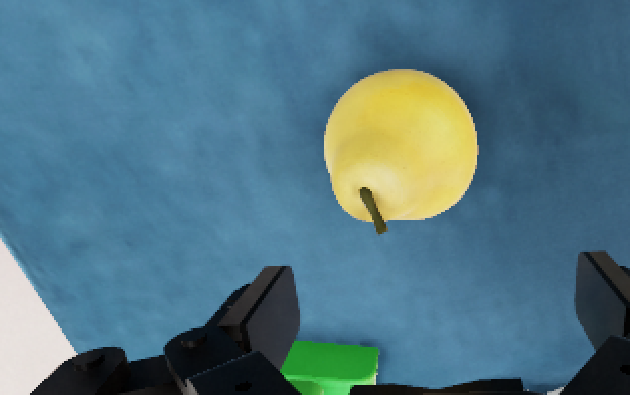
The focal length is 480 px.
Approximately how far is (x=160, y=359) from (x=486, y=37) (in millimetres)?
210

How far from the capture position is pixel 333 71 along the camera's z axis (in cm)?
26.2

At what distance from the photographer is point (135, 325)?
35.7 centimetres

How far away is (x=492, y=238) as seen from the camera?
27.9 centimetres

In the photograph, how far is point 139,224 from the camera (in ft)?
1.06

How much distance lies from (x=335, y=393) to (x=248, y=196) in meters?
0.14

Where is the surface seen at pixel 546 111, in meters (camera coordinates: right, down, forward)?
(0.130, -0.047, 0.244)

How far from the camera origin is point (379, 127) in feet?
0.65

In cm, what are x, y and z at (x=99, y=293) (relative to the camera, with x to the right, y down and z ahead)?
(-12.8, 6.6, 35.0)

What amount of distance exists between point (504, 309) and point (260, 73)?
0.680 feet

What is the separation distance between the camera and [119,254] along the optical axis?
0.34 meters

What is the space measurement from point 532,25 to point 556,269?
148 millimetres

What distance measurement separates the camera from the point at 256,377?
0.08m

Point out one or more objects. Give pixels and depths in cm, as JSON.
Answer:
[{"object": "yellow pear", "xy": [397, 174], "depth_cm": 18.8}]

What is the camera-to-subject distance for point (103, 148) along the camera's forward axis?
0.31 meters
